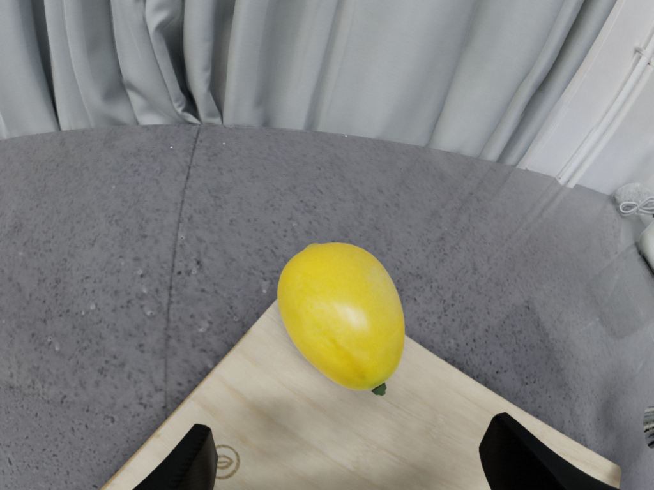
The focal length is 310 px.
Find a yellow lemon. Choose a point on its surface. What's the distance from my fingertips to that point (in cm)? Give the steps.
Where the fingertips would meet: at (353, 445), depth ≈ 9.1 cm
Yellow lemon: at (359, 337), depth ≈ 13.6 cm
Forward = object depth - fingertip depth = 13.6 - 9.1 = 4.5 cm
Right of the fingertips ≈ 0.6 cm
Down from the fingertips ≈ -2.7 cm
Straight-line distance = sqrt(forward^2 + right^2 + down^2) = sqrt(4.5^2 + 0.6^2 + (-2.7)^2) = 5.3 cm
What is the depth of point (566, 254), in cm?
35.9
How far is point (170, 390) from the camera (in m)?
0.161
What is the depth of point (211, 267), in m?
0.224
